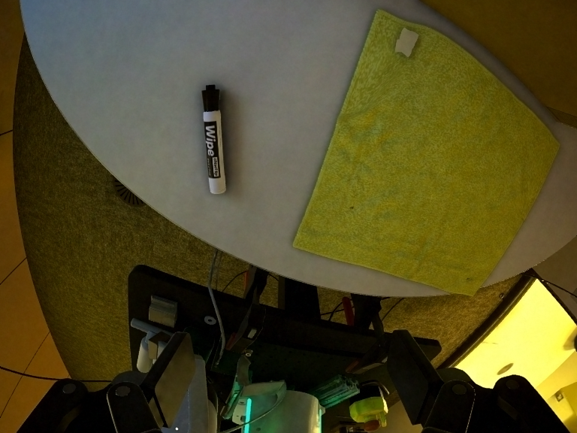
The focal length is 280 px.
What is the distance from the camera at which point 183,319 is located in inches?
15.92

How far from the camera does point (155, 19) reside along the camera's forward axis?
0.226m

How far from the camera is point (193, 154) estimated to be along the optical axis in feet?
0.989

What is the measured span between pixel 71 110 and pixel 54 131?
1.087 meters

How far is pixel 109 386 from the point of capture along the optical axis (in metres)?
0.066

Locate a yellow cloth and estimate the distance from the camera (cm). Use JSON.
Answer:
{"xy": [423, 180], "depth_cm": 31.1}

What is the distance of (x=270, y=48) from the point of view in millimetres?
250

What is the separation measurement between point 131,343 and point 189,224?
0.319 m

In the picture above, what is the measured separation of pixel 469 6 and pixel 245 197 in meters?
0.327

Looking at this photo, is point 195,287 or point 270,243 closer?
point 270,243

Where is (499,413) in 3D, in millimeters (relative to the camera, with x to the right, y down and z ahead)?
(63, 59, 50)

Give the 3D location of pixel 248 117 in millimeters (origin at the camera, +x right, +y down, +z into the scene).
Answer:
(-43, -107, 284)

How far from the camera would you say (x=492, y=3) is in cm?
14.0

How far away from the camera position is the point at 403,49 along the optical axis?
9.42 inches

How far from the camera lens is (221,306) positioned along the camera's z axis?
38.8 centimetres

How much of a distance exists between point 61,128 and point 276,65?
1254 mm

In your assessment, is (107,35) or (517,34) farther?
(107,35)

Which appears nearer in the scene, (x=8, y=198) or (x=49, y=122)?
(x=49, y=122)

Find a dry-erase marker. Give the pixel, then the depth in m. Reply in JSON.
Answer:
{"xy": [217, 174], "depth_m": 0.294}

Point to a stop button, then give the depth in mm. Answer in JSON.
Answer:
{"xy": [366, 400], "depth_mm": 487}
